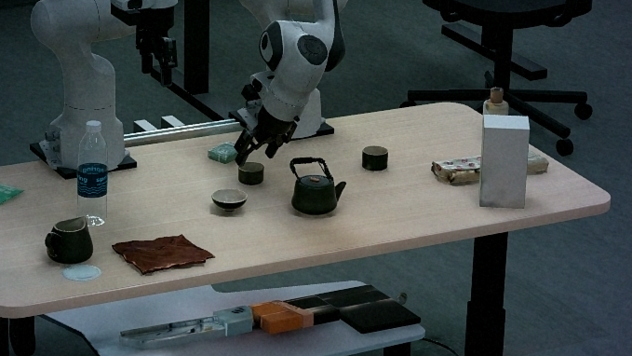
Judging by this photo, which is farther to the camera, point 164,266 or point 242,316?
point 242,316

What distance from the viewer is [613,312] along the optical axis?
5628 mm

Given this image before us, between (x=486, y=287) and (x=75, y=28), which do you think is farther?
(x=486, y=287)

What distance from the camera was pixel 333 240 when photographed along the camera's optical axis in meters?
4.259

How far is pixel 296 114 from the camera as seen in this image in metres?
4.356

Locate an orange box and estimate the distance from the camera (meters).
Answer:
[279,312], 5.064 meters

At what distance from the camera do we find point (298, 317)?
5047 mm

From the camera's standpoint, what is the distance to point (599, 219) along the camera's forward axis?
20.447 feet

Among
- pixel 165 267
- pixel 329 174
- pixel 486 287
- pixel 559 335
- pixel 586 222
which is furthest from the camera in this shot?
pixel 586 222

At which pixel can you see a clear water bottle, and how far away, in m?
(88, 186), 4.257 m

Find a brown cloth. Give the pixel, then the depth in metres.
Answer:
(164, 257), 4.135 metres

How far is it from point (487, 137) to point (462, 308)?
1306mm

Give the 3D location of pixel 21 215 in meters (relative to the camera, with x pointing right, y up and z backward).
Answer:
(-0.610, -0.078, -4.335)

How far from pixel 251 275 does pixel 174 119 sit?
83.2 centimetres

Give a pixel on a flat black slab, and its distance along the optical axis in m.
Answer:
(387, 312), 5.125 m

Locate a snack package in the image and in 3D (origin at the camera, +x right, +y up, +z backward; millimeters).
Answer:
(456, 174), at (305, 7, -4552)

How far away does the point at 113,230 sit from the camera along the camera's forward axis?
4276mm

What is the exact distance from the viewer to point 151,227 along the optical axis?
429.5 centimetres

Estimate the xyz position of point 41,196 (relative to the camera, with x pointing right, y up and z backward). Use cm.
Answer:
(-58.3, -3.9, -443.7)

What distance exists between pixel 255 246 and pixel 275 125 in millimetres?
295

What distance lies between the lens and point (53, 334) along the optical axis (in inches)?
212.99

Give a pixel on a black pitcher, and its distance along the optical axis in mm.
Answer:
(75, 239), 4091 mm

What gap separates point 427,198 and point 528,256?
1.531m
